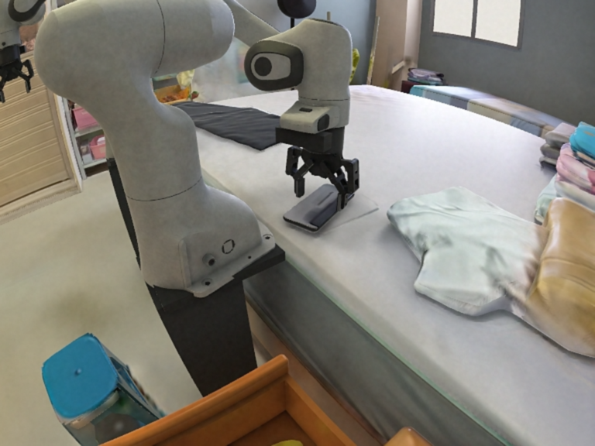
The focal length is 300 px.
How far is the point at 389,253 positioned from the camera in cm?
49.2

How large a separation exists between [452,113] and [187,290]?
1.723 meters

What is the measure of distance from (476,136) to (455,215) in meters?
0.961

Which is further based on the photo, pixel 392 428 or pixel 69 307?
pixel 69 307

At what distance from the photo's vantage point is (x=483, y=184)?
73.5 centimetres

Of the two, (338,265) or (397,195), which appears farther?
(397,195)

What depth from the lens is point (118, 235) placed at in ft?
4.482

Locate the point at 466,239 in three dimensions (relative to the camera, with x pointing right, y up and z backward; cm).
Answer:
(25.7, -2.5, -41.1)

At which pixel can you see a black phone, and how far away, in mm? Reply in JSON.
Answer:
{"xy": [320, 214], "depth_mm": 560}

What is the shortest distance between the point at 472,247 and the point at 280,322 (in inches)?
15.18

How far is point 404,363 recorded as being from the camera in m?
0.338

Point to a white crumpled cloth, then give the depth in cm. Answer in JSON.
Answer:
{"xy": [484, 241], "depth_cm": 39.7}

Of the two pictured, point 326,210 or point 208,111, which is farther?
point 208,111

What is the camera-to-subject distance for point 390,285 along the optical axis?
430 mm

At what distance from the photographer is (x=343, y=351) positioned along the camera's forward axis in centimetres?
43.9

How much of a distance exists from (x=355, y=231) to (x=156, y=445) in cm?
47.2

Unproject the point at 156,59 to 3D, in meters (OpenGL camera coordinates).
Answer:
(-0.148, 0.173, -0.264)

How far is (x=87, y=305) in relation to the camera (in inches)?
38.38

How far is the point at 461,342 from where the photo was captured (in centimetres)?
33.6
